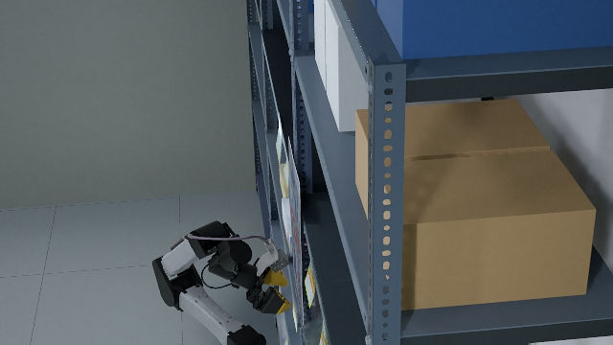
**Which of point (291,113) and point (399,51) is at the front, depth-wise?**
point (399,51)

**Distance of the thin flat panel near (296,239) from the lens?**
about 268cm

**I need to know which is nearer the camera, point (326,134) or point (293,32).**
point (326,134)

